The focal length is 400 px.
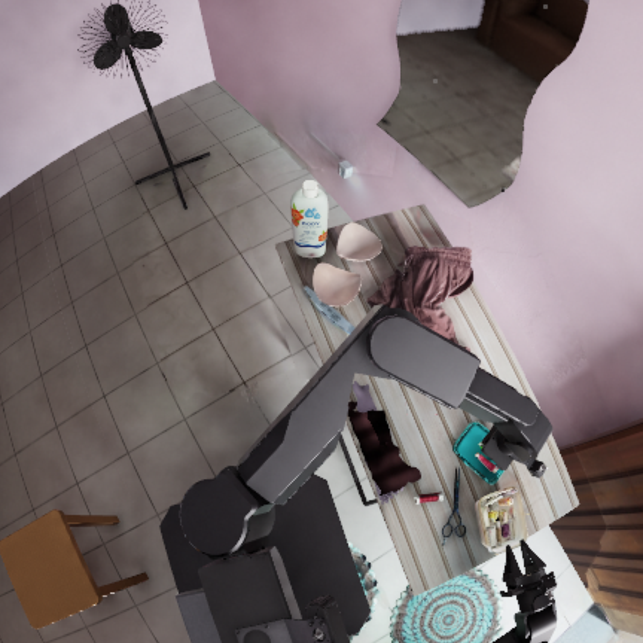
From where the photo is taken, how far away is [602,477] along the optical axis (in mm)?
957

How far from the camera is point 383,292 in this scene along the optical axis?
3.070 ft

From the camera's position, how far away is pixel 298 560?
112.1 cm

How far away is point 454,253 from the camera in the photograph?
949mm

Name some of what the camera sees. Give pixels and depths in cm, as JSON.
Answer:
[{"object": "wooden stool", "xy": [46, 542], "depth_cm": 92.3}, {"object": "translucent plastic tub", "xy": [517, 508], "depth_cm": 70.4}, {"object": "black fan", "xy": [137, 40], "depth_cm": 134.0}, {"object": "white lotion bottle", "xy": [305, 221], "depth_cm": 87.1}]

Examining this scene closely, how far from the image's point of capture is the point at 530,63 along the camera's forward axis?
0.698 meters

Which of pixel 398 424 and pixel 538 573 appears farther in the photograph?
pixel 398 424

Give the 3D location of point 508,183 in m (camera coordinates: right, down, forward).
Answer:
(0.519, -0.388, 0.985)

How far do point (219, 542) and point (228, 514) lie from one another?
4.7cm

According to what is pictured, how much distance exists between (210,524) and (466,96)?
1.158 meters

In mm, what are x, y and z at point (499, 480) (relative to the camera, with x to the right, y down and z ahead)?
(396, 339, 768)

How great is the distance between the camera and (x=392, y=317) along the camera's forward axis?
527 millimetres

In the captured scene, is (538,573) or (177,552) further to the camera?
(177,552)

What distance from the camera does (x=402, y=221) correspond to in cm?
106.9

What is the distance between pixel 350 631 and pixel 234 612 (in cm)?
84.4

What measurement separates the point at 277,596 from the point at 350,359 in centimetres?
35.4

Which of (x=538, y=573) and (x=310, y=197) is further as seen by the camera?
(x=310, y=197)

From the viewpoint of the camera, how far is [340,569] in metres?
1.109
